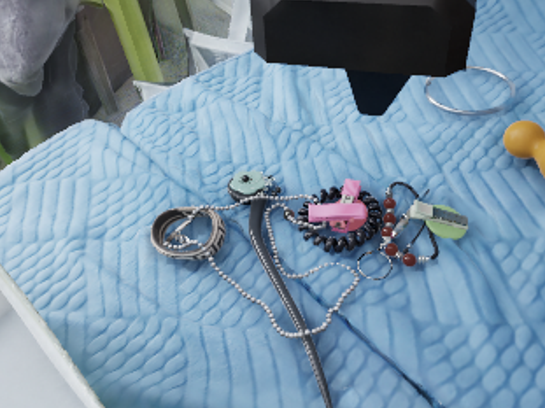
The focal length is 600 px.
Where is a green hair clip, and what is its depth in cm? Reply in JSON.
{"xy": [437, 221], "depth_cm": 36.6}
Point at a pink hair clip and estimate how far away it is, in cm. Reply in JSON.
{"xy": [328, 214], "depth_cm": 37.8}
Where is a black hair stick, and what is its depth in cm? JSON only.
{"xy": [272, 274], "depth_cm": 35.8}
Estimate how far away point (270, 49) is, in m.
0.18
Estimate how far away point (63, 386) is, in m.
0.34
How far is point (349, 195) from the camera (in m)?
0.39
